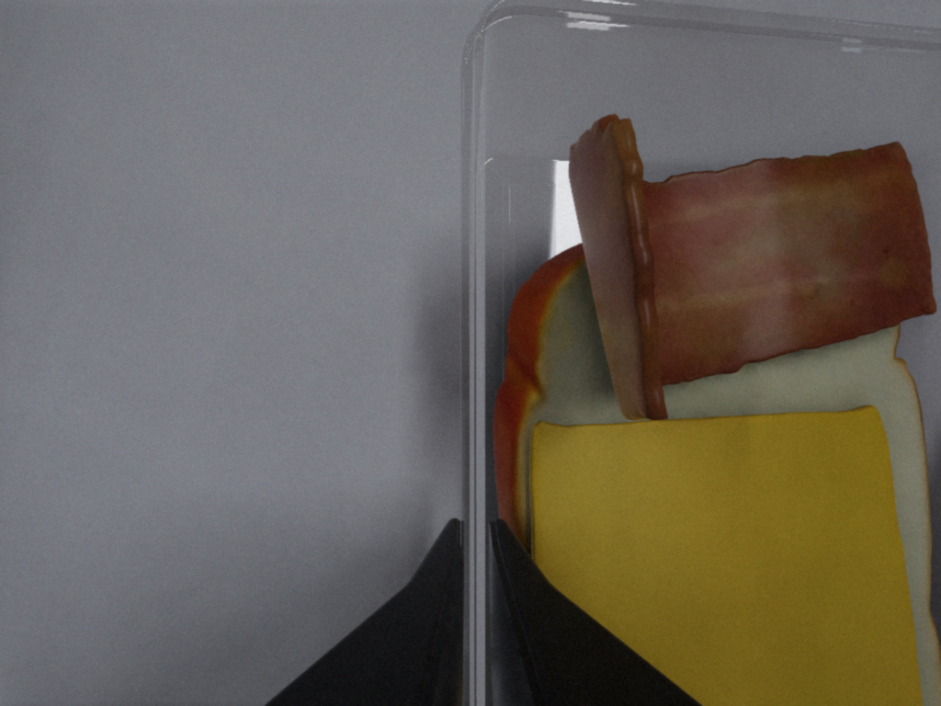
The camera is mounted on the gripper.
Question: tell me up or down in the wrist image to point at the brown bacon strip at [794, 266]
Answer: Up.

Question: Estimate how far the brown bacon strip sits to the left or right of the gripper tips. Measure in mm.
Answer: 71 millimetres right.

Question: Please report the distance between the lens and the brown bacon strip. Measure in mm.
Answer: 115 millimetres.

